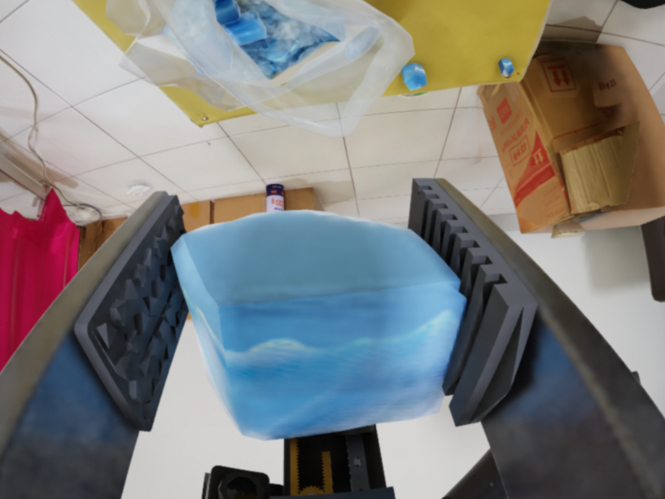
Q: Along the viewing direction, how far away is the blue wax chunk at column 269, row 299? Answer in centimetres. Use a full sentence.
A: Looking through the camera, the blue wax chunk at column 269, row 299 is about 4.3 centimeters away.
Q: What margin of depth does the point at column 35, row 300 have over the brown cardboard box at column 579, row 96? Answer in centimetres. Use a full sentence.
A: Relative to the brown cardboard box at column 579, row 96, the point at column 35, row 300 is further back by 34.0 centimeters.
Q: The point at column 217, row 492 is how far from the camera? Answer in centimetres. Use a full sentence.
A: The picture puts the point at column 217, row 492 at a depth of 10.8 centimeters.
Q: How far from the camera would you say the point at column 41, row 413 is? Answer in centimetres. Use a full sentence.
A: The camera's distance to the point at column 41, row 413 comes out to 2.4 centimeters.
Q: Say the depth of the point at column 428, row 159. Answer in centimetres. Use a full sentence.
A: The range from the camera to the point at column 428, row 159 is 111.5 centimeters.
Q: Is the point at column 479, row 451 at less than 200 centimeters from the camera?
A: Yes
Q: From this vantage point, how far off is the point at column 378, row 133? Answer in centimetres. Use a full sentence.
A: The distance from the camera to the point at column 378, row 133 is 95.1 centimeters.
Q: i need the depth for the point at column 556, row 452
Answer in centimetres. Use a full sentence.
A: Seen from the camera, the point at column 556, row 452 lies at a depth of 2.8 centimeters.
